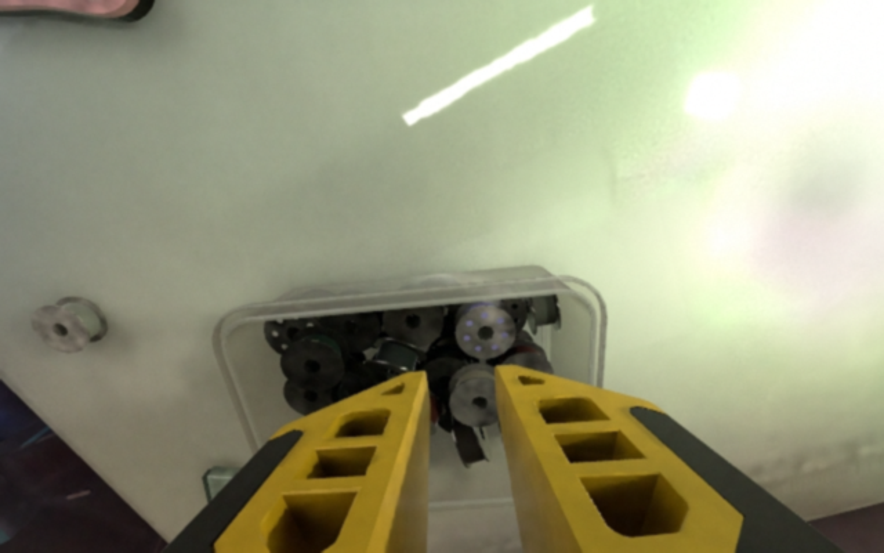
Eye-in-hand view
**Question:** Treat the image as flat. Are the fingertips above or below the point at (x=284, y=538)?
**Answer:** above

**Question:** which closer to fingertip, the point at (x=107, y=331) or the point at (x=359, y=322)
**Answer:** the point at (x=359, y=322)

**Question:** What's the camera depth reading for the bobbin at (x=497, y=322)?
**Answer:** 0.123 m

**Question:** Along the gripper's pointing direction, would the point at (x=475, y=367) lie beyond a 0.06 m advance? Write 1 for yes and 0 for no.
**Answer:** 0

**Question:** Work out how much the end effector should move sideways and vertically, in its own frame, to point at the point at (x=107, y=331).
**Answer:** left by 0.144 m, down by 0.018 m

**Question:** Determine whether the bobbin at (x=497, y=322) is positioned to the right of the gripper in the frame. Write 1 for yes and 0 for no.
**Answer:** 1

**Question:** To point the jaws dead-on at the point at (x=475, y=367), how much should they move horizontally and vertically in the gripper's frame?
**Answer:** right by 0.007 m, down by 0.017 m

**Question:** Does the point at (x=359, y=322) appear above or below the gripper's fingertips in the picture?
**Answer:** above

